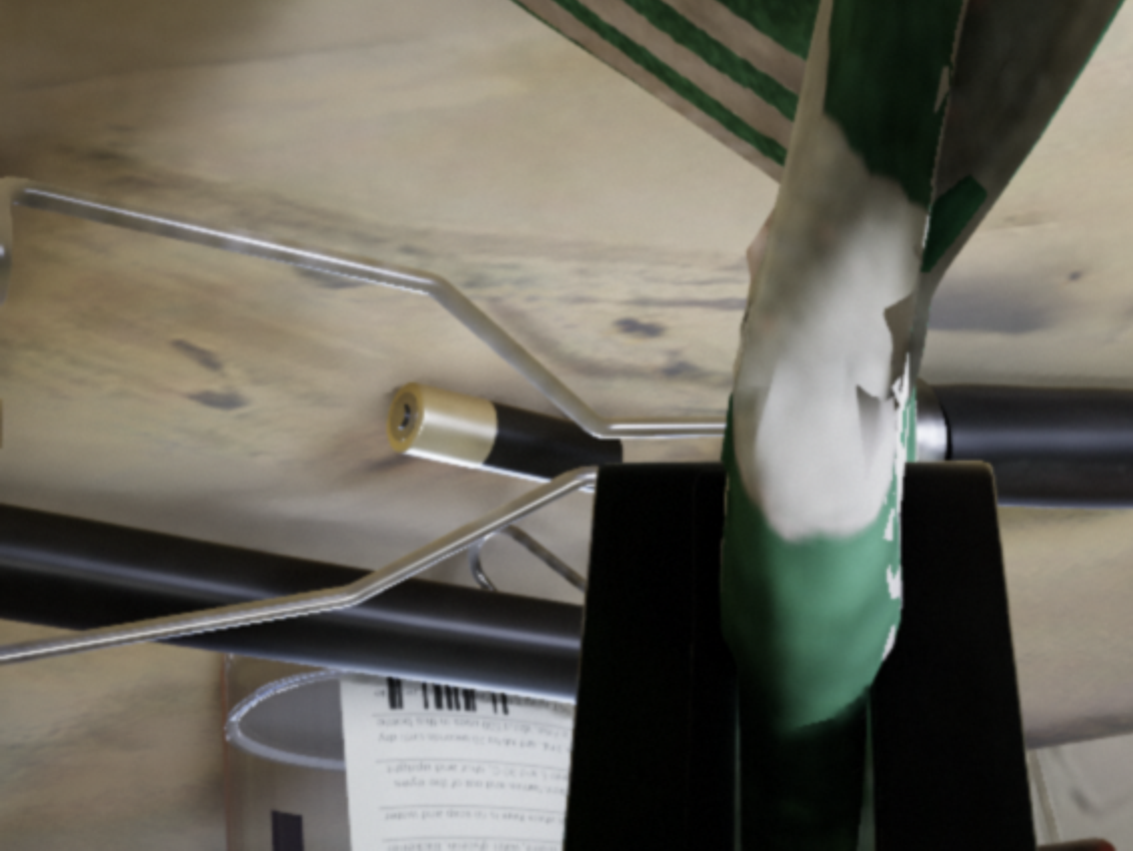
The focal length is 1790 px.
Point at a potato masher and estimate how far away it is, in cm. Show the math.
Location: (1109, 469)
Endpoints: (1125, 508), (1128, 388)
Apparent size = √((1128 - 1125)² + (508 - 388)²) = 120 px
Actual size ≈ 2.7 cm
Depth = focal length × actual size / apparent size = 1790 × 2.7 / 120 = 40.3 cm
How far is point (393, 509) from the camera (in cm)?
40.1
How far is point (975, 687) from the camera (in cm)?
7.9
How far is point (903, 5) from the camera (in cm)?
6.7
